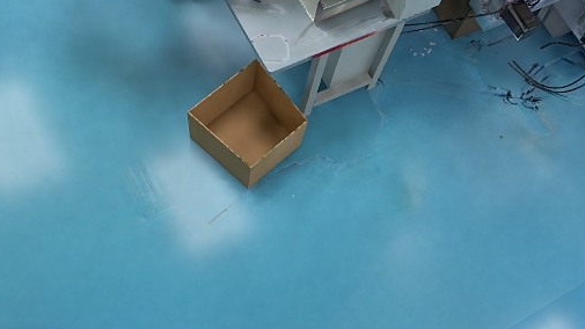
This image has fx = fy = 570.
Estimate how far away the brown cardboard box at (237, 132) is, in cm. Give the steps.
Actual size ~ 41.1 cm
Edges: (210, 156), (285, 93)
Size in the image = sqrt((285 - 210)**2 + (156 - 93)**2) = 98 px
Distance = focal length * actual size / size in the image = 570 * 41.1 / 98 = 239.1 cm
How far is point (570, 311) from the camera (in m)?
2.50
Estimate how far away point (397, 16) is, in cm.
211.2
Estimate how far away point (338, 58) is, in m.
2.31
